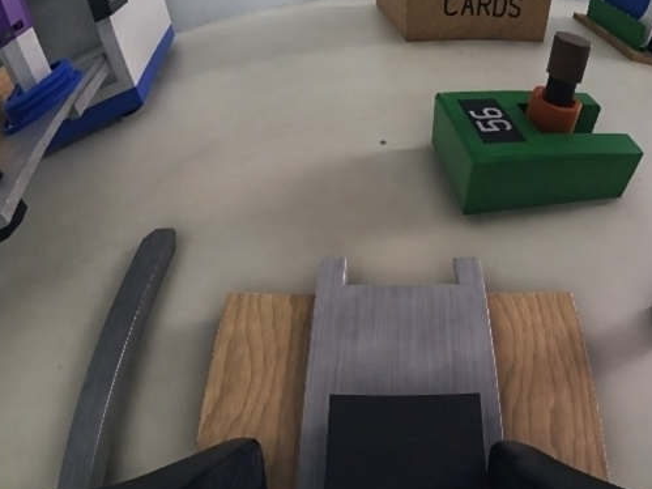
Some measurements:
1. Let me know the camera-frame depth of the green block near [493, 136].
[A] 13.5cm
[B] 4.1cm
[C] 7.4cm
[A]
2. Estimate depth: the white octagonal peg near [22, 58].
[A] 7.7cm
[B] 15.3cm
[B]
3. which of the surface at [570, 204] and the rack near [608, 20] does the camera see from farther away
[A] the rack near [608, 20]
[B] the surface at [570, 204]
[A]
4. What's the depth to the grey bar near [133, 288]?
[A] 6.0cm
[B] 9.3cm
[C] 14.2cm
[C]
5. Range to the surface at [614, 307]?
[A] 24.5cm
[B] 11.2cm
[B]
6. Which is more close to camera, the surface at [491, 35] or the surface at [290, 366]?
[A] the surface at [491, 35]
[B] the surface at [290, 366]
[B]
